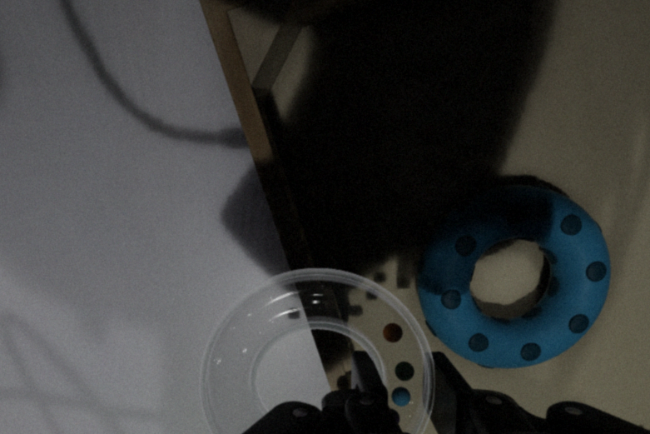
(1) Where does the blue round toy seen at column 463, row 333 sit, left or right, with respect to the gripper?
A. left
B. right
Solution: B
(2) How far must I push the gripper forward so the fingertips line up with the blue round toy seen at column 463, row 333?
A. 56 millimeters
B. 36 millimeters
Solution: A
